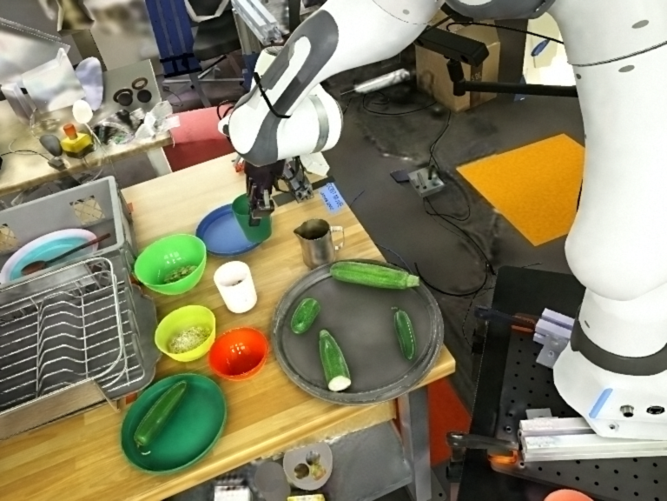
Query: Along the viewing direction, how far away is the silver metal pitcher located at (308, 233)? In cm, please. Tell me briefly.
Result: Roughly 120.5 centimeters from the viewpoint.
Query: The point at (543, 434) and the bright green bowl located at (179, 245): how much farther off is the second one? In cm, please. Tell me briefly.
Result: About 43.6 centimeters further away.
Query: Along the viewing direction, how far away is the dark green cup located at (253, 234)? In cm, please. Tell me briefly.
Result: 110.1 centimeters from the camera.
Query: Next: the large green zucchini located at (382, 280) or the point at (89, 391), which is closer to the camera? Tell me briefly.
Result: Should be the point at (89, 391).
Query: Determine the distance from the bright green bowl located at (179, 245) to the dark green cup located at (253, 234). In cm, please. Tell me briefly.
Result: Somewhere around 23.9 centimeters.
Query: In the actual world, the point at (89, 391) is how far from the silver metal pitcher located at (308, 233)? In cm, please. Tell me briefly.
Result: The distance is about 53.4 centimeters.
Query: Is the white mug located at (237, 300) less than 180 centimeters from the camera?
Result: Yes.
